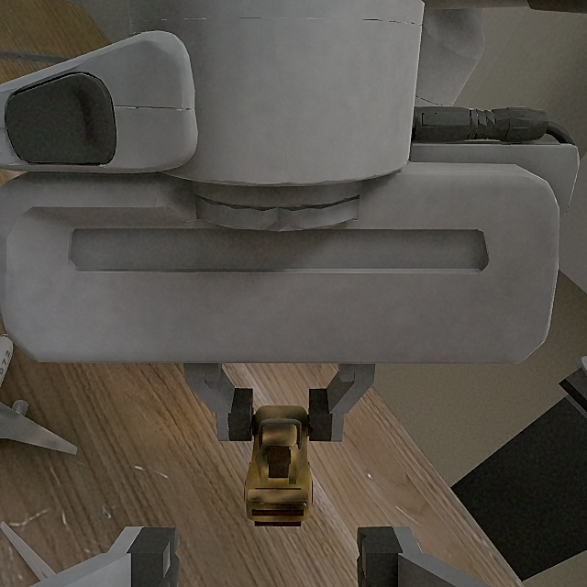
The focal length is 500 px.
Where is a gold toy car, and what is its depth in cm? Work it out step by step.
Position in the image: (287, 426)
Opposite edges: (249, 465), (309, 465)
Size in the image = 309 - 249 = 60 px
Physical size: about 2.3 cm
Distance = focal length * physical size / size in the image = 500 * 2.3 / 60 = 19.2 cm
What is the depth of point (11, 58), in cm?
65.3
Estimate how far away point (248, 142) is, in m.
0.128
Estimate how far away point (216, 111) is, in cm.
12.7
